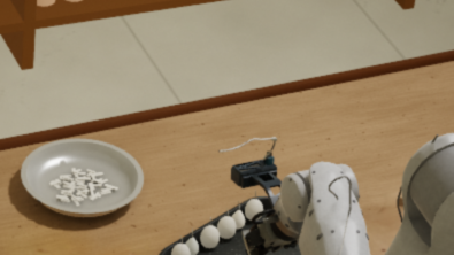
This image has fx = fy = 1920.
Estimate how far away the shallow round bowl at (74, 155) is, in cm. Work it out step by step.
True size ≈ 21.0 cm
Opposite edges: (20, 178), (143, 178)
Size in pixels = 143 − 20 = 123 px
Depth = focal length × true size / size in pixels = 1920 × 21.0 / 123 = 327.8 cm
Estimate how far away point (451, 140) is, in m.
2.434
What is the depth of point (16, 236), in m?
3.201
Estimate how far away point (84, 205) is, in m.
3.265
